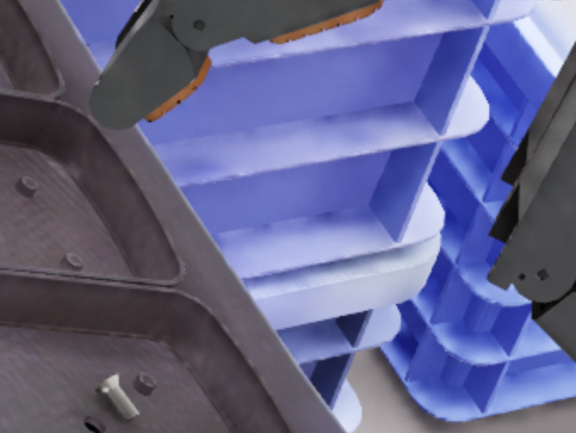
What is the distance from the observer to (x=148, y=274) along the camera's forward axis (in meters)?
0.735

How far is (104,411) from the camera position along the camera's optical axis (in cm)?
68.3

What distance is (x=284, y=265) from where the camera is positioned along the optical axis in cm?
141.5

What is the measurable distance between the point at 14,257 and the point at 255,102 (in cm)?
64.0

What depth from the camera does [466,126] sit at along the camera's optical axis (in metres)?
1.411

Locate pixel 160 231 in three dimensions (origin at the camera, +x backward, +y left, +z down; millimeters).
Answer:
(-735, 34, 4)

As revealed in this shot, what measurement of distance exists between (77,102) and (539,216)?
0.308 meters

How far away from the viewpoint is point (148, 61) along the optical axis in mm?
561

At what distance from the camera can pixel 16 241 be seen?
2.365 ft

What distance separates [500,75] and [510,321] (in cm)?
17.3

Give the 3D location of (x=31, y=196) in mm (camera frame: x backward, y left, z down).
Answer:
(-741, 69, -5)

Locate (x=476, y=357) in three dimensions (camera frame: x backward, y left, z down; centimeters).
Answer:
(-179.0, -12.3, 9.2)

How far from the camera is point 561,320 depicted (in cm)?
51.4

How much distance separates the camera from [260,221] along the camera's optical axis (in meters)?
1.430

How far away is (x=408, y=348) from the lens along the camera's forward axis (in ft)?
6.110

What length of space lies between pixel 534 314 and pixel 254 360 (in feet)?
0.740
